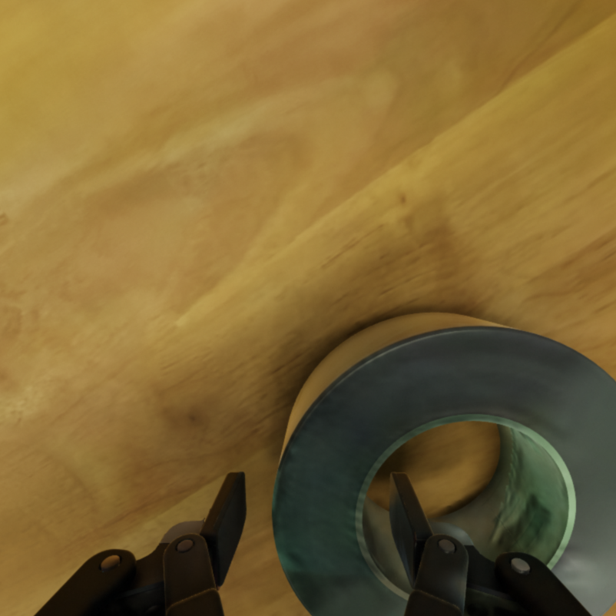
1. Which one is less deep in the scene, the spot at (x=347, y=486) or the spot at (x=537, y=27)?
The spot at (x=347, y=486).
2. Which one is less deep in the scene, the spot at (x=54, y=551) or the spot at (x=209, y=67)?
The spot at (x=209, y=67).
3. Checking: how far is the spot at (x=257, y=522) from my camera right now in inches?
7 inches.
4. distance camera the spot at (x=11, y=140)
(in inches)
6 inches.
5. Distance of the spot at (x=66, y=15) from the lens in inches?
6 inches.
